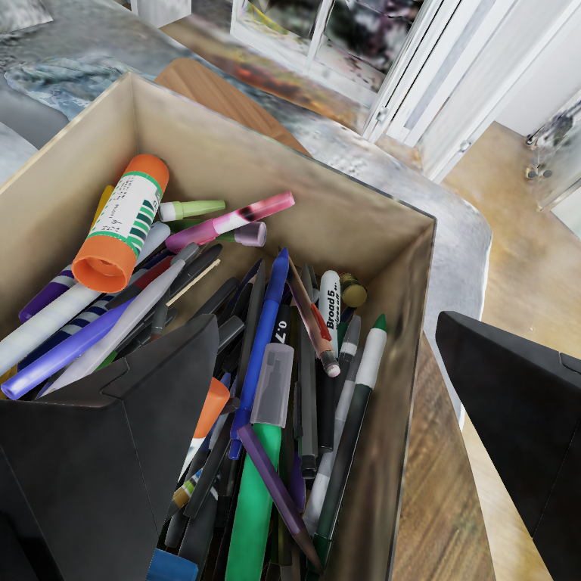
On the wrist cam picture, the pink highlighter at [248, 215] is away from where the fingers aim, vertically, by 1 cm up.
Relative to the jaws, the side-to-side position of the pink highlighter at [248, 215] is 4 cm left.
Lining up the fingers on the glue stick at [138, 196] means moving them 10 cm left and 2 cm up.
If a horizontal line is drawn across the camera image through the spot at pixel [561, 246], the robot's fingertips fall below it.
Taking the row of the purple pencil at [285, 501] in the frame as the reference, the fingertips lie above it.
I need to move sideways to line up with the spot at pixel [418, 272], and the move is 6 cm right.
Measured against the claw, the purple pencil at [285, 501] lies left.
